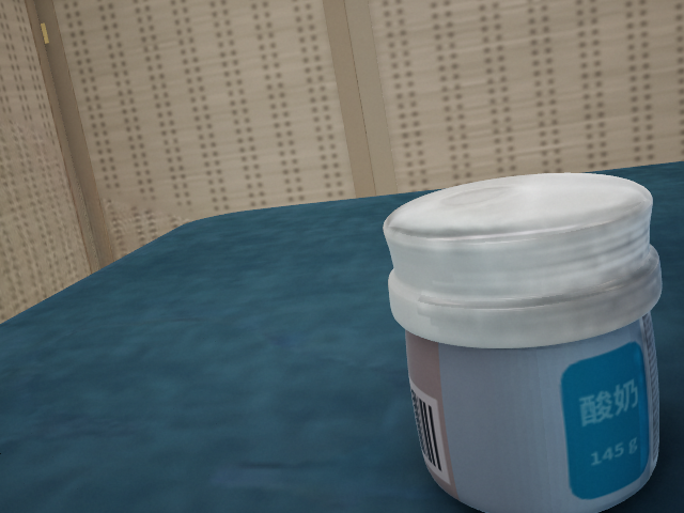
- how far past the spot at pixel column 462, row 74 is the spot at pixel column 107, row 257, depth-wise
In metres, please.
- Approximately 0.196 metres
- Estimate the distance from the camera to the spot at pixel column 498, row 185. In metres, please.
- Approximately 0.194 metres
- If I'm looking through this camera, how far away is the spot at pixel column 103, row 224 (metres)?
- Approximately 1.146 metres
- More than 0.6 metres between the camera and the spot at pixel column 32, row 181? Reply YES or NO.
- YES
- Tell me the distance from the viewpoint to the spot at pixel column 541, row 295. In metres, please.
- Approximately 0.160 metres
